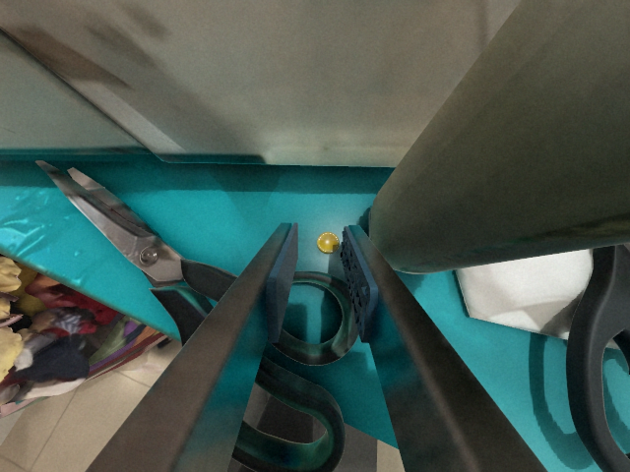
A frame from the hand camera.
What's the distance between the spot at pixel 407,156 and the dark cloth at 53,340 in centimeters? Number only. 93.1
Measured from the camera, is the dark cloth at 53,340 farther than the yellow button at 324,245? Yes.
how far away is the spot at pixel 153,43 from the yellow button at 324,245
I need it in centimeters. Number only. 10.6
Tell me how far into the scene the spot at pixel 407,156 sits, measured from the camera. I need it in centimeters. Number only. 7.0
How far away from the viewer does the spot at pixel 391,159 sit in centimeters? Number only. 11.3
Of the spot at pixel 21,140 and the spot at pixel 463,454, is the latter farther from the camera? No.
